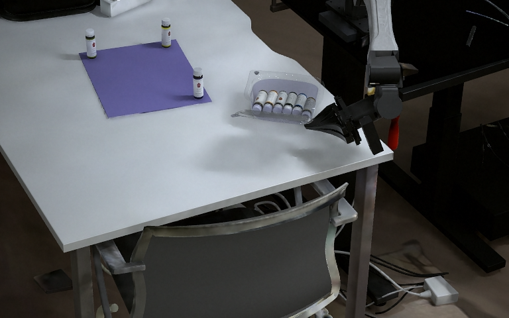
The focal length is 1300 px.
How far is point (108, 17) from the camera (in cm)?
351.3
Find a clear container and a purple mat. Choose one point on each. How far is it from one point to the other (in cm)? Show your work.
Clear container: pixel (260, 82), depth ≈ 315.4 cm
Purple mat: pixel (137, 69), depth ≈ 328.0 cm
Offset across the image ≈ 31.2 cm
Depth offset = 328.0 − 315.4 = 12.6 cm
Distance = √(offset across the image² + depth offset²) = √(31.2² + 12.6²) = 33.6 cm
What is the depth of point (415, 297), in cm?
372.1
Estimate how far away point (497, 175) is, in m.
3.99
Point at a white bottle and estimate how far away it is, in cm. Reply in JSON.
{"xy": [199, 88], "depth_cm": 314.4}
